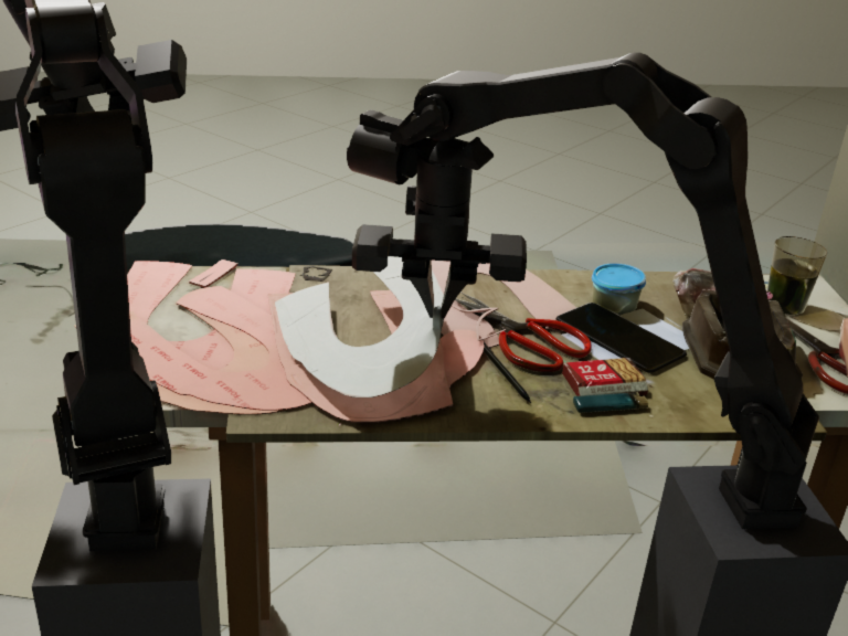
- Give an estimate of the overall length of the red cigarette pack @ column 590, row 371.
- 9.3 centimeters
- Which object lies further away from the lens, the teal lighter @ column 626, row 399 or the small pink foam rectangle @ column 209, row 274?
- the small pink foam rectangle
